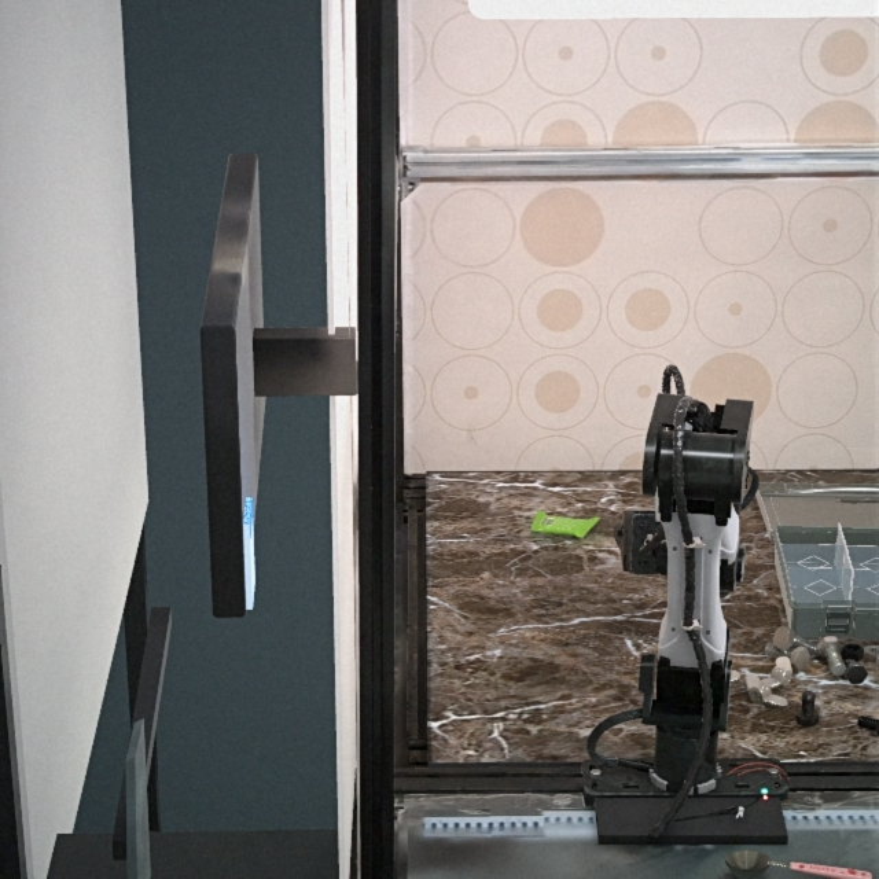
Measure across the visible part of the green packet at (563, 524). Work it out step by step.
True size ≈ 7.0 cm
Endpoints: (534, 521), (590, 528)
Apparent size = sqrt((590 - 534)^2 + (528 - 521)^2) = 56 px
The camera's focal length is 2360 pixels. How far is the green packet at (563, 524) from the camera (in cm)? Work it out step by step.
Depth = focal length * true size / apparent size = 2360 * 7.0 / 56 = 295.0 cm
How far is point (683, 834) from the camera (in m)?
2.253
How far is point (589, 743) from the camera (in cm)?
234.2
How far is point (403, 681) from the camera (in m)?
2.648
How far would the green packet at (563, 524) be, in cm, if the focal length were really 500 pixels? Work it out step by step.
Depth = focal length * true size / apparent size = 500 * 7.0 / 56 = 62.5 cm
